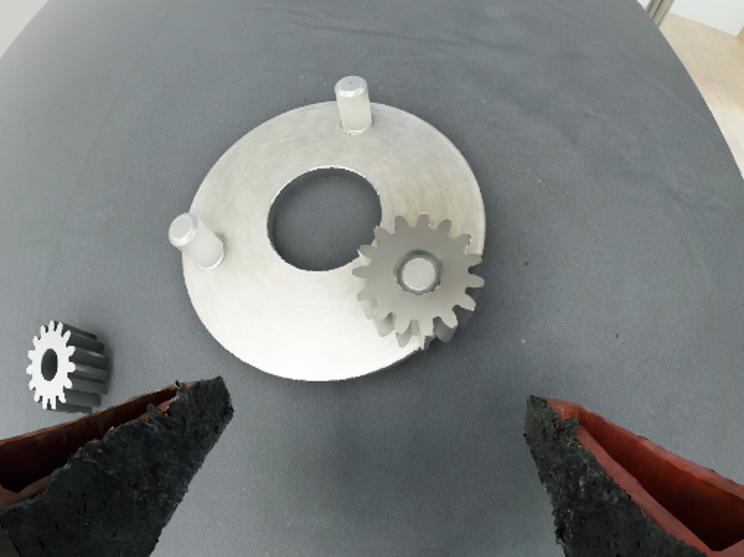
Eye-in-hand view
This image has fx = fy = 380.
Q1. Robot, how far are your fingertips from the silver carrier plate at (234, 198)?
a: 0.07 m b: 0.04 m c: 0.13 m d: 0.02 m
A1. c

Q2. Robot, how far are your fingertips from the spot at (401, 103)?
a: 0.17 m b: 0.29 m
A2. a

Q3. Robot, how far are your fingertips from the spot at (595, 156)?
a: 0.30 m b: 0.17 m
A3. b

